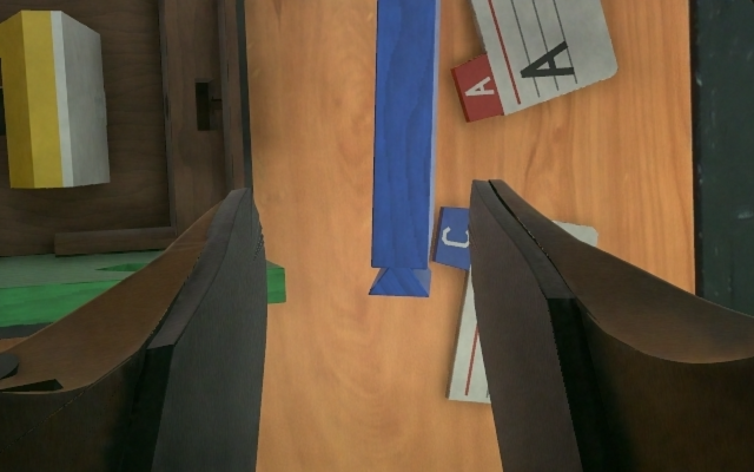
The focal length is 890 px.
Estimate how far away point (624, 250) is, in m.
0.420
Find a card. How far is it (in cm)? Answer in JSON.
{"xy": [542, 39], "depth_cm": 39.3}
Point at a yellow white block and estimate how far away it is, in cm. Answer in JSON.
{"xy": [58, 100], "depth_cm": 26.6}
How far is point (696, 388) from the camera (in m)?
0.059
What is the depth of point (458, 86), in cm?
38.2
